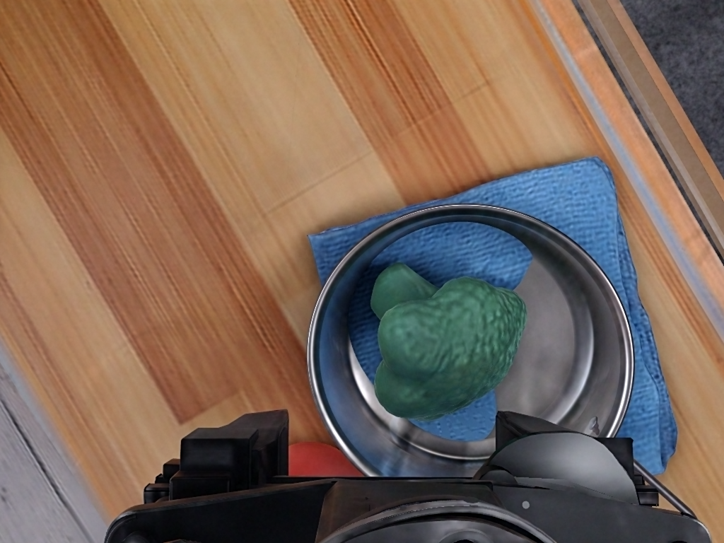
The distance of the point at x=636, y=312 from the green broccoli seen at x=425, y=322 is about 0.084 m.
The green broccoli seen at x=425, y=322 appears at a camera distance of 0.185 m.
The camera is separated from the point at x=257, y=22 by 0.241 m.
Measured from the camera, the farther of the point at x=160, y=232 and the point at x=402, y=372 is the point at x=160, y=232.
The distance from the camera to the point at x=545, y=538 is 0.071 m.
Measured from the camera, the point at x=502, y=253 is 0.226 m away.
A straight line from the point at x=73, y=385 to the point at x=402, y=372 would be 0.153 m long.
The range from the camera to the point at x=73, y=385 is 0.274 m.
